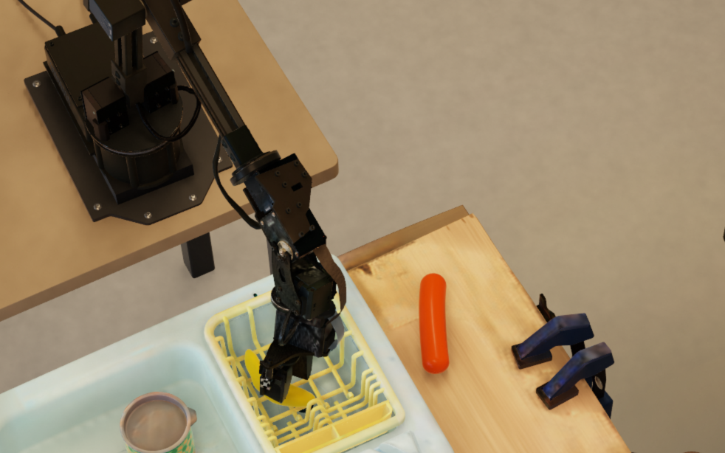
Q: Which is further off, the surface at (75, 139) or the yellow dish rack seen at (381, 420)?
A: The surface at (75, 139)
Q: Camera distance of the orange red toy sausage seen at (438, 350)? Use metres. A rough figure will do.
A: 2.0 m
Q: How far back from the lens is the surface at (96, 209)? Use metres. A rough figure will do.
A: 2.1 m
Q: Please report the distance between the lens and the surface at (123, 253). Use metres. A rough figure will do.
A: 2.1 m
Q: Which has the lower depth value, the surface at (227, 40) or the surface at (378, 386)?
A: The surface at (378, 386)
